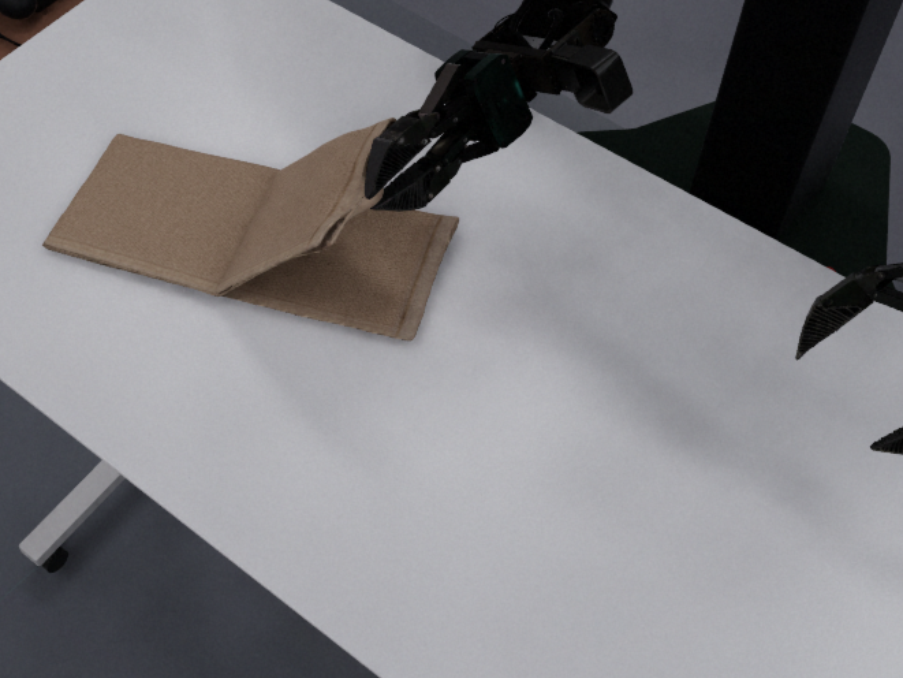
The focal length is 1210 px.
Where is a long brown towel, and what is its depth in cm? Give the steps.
Location: (145, 219)
Endpoints: (99, 158), (450, 241)
Size in pixels = √((450 - 99)² + (241 - 158)²) = 361 px
True size ≈ 38.8 cm
Distance = focal length × true size / size in pixels = 1210 × 38.8 / 361 = 130.0 cm
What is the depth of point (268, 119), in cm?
132.8
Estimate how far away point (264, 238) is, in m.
1.155
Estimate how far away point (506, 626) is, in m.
1.002
